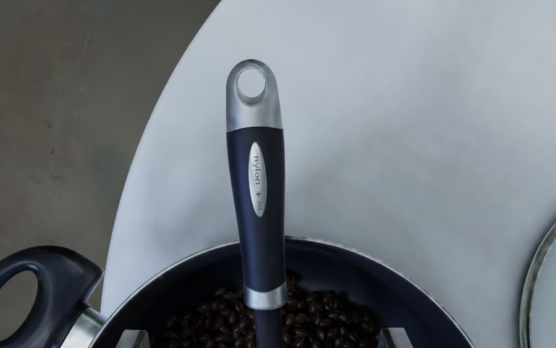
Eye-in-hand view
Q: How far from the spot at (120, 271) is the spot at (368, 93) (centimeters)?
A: 23.8 centimeters
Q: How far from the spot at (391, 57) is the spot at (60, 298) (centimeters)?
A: 30.2 centimeters
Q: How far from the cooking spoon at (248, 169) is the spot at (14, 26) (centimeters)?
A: 118.7 centimeters
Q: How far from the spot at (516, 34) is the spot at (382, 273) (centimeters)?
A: 24.2 centimeters
